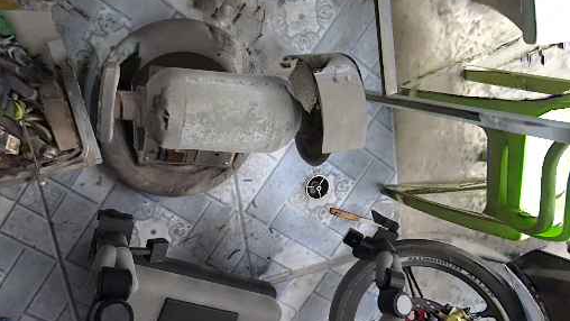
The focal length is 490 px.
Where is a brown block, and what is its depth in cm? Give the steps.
Pixel: (55, 116)
Opposite edges: (51, 97), (68, 149)
Size in pixels = sqrt((68 - 51)**2 + (149 - 97)**2) = 55 px
Actual size ~ 11.2 cm
Distance = focal length * actual size / size in pixels = 490 * 11.2 / 55 = 99.8 cm
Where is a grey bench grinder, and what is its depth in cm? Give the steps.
Pixel: (325, 94)
Opposite edges: (97, 118), (366, 107)
Size in pixels = sqrt((366 - 97)**2 + (118 - 107)**2) = 269 px
Actual size ~ 47.4 cm
Distance = focal length * actual size / size in pixels = 490 * 47.4 / 269 = 86.3 cm
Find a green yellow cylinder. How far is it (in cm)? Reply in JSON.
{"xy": [15, 107], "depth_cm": 97.5}
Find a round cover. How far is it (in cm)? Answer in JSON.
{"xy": [319, 190], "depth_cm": 140.6}
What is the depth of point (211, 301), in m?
1.228
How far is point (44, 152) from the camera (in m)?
1.030
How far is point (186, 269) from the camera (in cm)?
129.2
